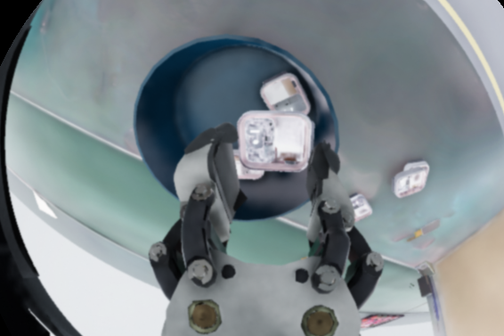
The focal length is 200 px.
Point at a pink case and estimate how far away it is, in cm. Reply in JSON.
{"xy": [289, 140], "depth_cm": 12.2}
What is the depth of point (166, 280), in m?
0.069
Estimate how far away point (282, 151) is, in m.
0.127
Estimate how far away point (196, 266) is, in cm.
6.1
